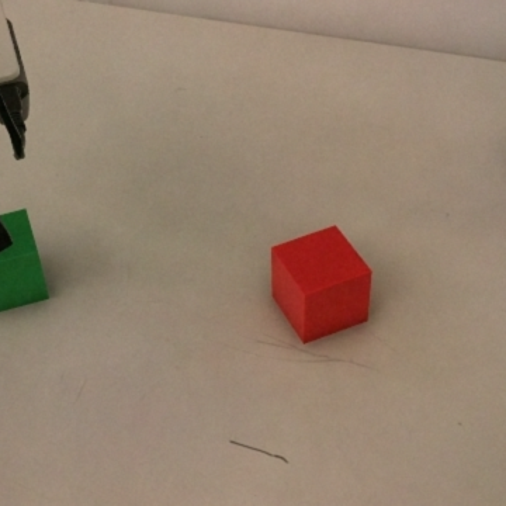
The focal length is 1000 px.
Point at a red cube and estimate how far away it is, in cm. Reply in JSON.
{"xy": [315, 277], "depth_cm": 66.8}
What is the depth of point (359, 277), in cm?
66.6
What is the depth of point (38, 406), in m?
0.684
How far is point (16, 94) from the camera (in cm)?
56.2
